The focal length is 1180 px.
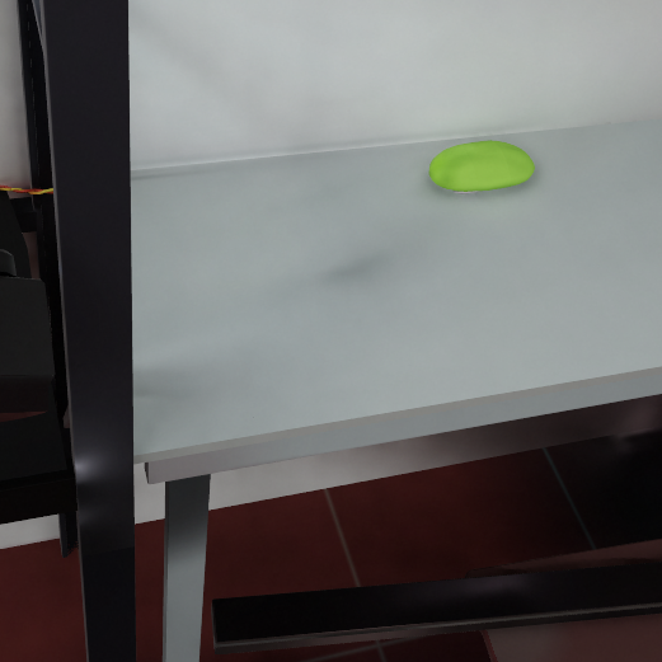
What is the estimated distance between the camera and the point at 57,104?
761mm

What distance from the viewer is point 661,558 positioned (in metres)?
1.518

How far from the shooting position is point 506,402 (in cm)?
119.1

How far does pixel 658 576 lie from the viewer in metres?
1.466

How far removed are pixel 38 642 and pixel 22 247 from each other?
0.723m

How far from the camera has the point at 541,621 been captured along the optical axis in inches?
56.25

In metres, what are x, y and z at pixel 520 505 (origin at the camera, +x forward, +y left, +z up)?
(1.973, -0.317, -0.291)

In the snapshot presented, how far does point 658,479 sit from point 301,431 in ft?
3.631

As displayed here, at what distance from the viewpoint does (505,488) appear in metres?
1.993

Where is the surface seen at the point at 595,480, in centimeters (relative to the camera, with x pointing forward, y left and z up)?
(202.4, -45.5, -25.8)

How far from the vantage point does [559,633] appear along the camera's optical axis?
1430 millimetres

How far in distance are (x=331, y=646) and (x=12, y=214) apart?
2.760ft

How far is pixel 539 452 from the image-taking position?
2.053 metres
